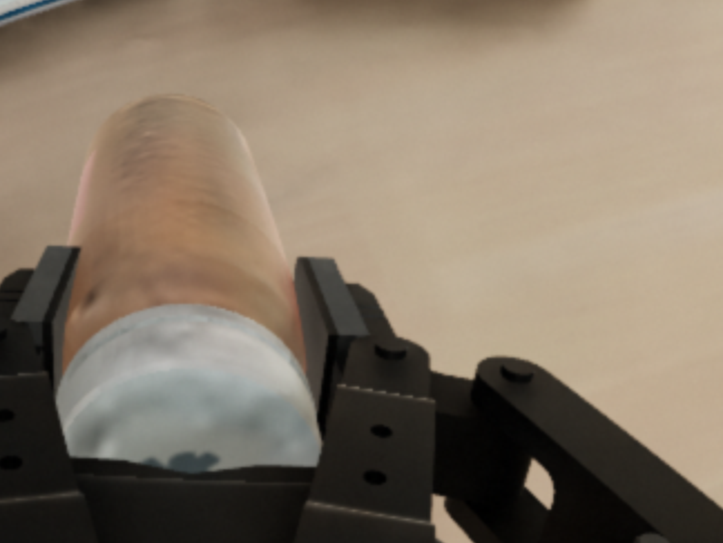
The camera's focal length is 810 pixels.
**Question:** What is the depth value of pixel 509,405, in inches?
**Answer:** 4 inches.

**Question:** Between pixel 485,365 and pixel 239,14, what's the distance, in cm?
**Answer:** 26 centimetres.

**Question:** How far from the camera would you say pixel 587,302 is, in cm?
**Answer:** 41 centimetres.

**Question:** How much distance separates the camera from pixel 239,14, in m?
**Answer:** 0.33 metres.

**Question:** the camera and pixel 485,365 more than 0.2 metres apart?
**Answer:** Nope.

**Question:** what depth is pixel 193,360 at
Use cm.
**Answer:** 10 centimetres.

